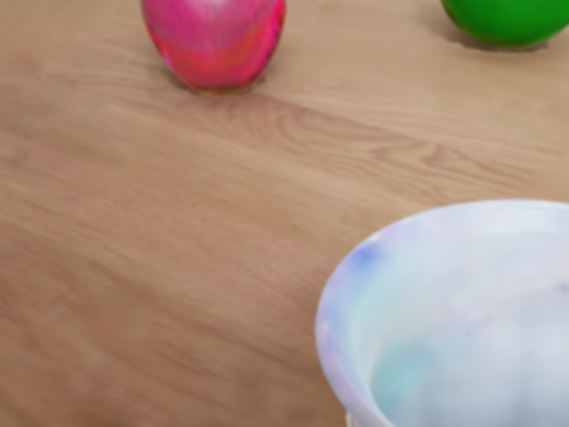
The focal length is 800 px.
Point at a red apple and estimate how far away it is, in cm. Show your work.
Pixel: (225, 22)
Edges: (144, 21), (284, 21)
Span in pixels = 284 − 144 = 140 px
Physical span ≈ 7.0 cm
Distance = focal length × physical span / span in pixels = 800 × 7.0 / 140 = 40.0 cm
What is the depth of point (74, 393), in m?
0.242
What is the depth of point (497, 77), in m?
0.454
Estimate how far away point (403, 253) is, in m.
0.172
